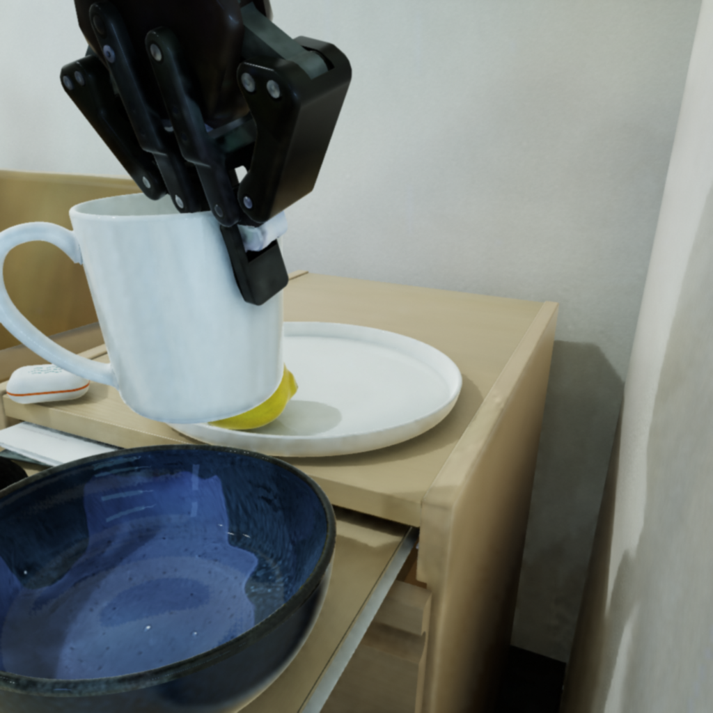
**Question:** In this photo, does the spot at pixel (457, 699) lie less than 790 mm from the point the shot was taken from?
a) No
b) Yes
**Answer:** b

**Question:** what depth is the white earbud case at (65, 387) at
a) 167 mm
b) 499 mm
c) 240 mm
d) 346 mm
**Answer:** b

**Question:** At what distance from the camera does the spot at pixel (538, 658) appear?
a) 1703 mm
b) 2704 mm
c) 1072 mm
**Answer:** c

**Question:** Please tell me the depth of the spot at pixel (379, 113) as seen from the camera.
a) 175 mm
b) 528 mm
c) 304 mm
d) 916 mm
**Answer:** d

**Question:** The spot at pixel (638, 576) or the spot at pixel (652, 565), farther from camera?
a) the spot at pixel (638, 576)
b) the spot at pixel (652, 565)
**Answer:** a

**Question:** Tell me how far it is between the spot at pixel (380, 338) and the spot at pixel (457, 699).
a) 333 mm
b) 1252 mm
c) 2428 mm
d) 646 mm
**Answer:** a

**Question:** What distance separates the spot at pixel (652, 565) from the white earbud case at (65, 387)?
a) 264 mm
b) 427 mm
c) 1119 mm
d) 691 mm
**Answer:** b

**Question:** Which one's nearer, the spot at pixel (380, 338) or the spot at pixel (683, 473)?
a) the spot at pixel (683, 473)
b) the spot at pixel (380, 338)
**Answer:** a

